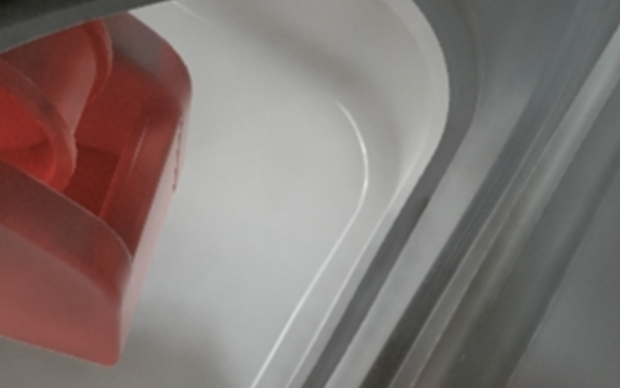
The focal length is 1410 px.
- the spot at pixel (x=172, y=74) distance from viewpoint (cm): 18.1
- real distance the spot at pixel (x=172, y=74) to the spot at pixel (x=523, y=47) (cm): 5.1
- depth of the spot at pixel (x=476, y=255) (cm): 15.7
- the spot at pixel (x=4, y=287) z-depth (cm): 17.5
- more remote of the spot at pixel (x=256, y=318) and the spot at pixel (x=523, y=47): spot at pixel (x=256, y=318)
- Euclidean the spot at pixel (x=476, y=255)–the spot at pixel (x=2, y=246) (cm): 5.5
